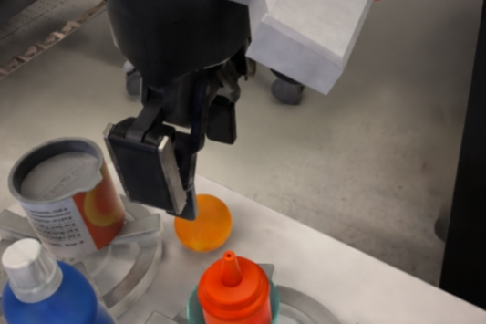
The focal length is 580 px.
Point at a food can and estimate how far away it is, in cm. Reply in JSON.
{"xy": [65, 224], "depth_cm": 38.9}
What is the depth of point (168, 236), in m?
0.450
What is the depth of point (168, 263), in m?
0.430
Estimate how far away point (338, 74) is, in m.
0.224
